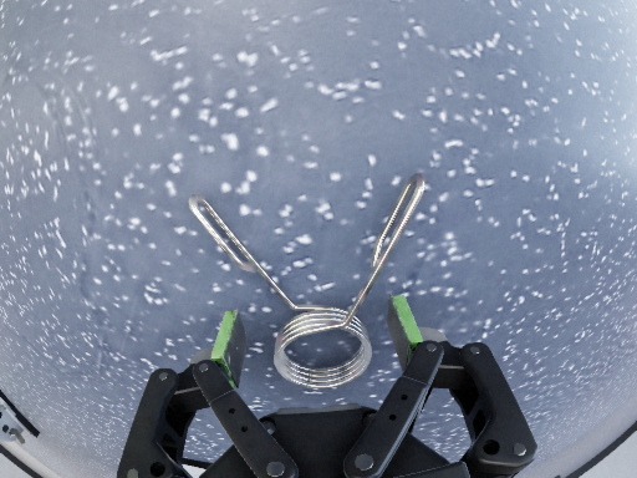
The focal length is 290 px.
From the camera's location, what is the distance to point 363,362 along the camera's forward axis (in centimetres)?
16.2

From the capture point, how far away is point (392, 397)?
0.08m

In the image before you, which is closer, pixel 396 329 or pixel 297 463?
pixel 297 463

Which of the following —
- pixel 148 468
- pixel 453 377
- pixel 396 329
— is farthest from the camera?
pixel 396 329

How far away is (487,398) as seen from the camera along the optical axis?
7.8 cm

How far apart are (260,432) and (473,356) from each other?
0.278 feet

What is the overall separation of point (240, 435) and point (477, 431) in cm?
8.9

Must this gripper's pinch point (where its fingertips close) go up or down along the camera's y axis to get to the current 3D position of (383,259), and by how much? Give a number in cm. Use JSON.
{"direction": "up", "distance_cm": 3.0}

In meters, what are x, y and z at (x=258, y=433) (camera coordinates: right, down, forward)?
(-0.019, 0.062, 0.075)

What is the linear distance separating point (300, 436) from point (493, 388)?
0.07 metres

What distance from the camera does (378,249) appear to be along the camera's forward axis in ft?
0.45

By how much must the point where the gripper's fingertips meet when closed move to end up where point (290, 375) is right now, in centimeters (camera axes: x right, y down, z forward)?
(-1.5, 4.6, 0.3)

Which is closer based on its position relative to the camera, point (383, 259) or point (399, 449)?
point (399, 449)

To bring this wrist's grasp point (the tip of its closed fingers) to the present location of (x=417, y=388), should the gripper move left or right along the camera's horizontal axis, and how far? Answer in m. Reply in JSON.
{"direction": "right", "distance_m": 0.036}

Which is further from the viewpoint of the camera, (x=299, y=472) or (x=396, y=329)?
(x=396, y=329)

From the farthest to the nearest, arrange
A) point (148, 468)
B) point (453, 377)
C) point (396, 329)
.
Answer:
point (396, 329)
point (453, 377)
point (148, 468)

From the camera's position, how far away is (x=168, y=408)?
0.10 meters

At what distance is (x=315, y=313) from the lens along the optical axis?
15.5 cm

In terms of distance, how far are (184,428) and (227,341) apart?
0.05 meters

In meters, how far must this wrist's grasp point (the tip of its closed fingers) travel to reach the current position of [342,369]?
0.05

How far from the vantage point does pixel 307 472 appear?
0.07 meters

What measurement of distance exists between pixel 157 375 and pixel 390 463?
0.10m

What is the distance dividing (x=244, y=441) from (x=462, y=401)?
9.1cm

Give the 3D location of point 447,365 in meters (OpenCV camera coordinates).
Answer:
(0.053, 0.052, 0.101)

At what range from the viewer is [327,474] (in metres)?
0.07

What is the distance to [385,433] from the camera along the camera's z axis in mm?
71

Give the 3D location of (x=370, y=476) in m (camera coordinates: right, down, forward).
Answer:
(0.014, 0.066, 0.059)
